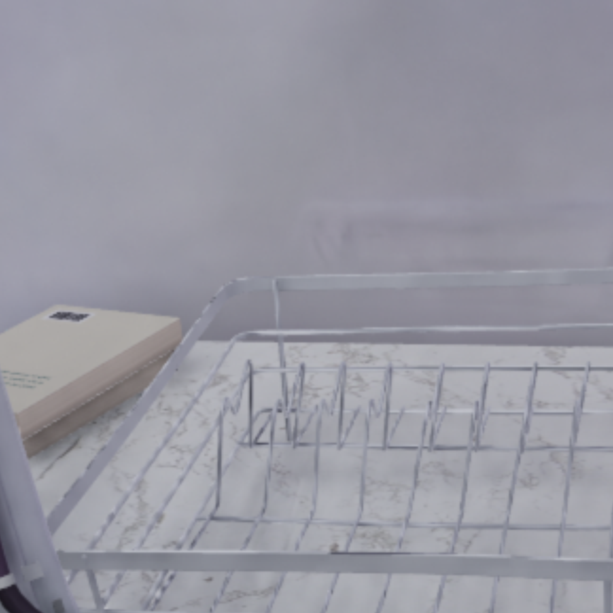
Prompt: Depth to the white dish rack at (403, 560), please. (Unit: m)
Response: 0.698 metres.

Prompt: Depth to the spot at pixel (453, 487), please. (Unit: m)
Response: 1.025 metres.

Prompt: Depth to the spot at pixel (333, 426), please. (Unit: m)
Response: 1.136 metres.

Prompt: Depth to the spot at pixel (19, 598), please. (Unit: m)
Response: 0.497 metres.

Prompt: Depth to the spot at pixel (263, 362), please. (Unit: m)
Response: 1.271 metres.

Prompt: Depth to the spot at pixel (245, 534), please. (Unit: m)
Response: 0.988 metres.

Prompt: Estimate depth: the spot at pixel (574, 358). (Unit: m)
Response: 1.216 metres.

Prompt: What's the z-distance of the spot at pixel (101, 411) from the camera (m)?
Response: 1.195 metres.

